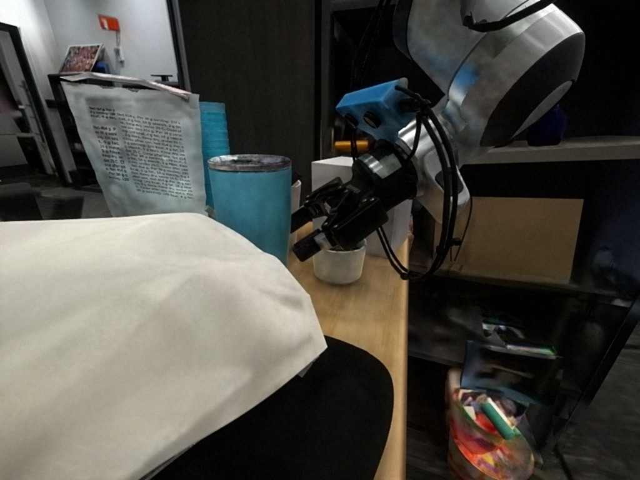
(1) Is the pouch at (128, 137) more than 90 cm from where the picture was taken? Yes or no?
Solution: no
(2) What's the distance to the surface at (515, 220) from the camera position? Use a full sentence.
Solution: The surface at (515, 220) is at a depth of 85.1 cm.
(3) Which lies at a shorter distance from the camera: the surface at (112, 439) or the surface at (485, 305)? Use a full sentence.
Solution: Comparing how far the surface at (112, 439) and the surface at (485, 305) are from the camera, the nearer is the surface at (112, 439).
(4) Kindly provide the distance between the surface at (451, 22) and the pouch at (128, 137). Use a full sentence.
Solution: distance from the surface at (451, 22) to the pouch at (128, 137) is roughly 51.1 cm
(5) Okay, the surface at (42, 465) versus the surface at (451, 22): which one's closer to the camera? Use a full sentence.
Solution: Weighing the surface at (42, 465) against the surface at (451, 22) for camera distance, the nearer is the surface at (42, 465).
(6) What's the distance between the surface at (485, 305) and the surface at (42, 465)? Use a full sentence.
Solution: The segment joining the surface at (485, 305) and the surface at (42, 465) has a length of 121.8 cm.
(7) I'd like to know which is nearer the camera: the surface at (482, 407) or the surface at (462, 301). Use a full sentence.
Solution: For the surface at (482, 407) versus the surface at (462, 301), closer to the camera is the surface at (482, 407).
(8) Estimate, in the real 3D scene, the distance from the surface at (112, 439) to the surface at (515, 220). Use a full sentence.
Solution: The surface at (112, 439) and the surface at (515, 220) sit about 102.5 cm from each other.
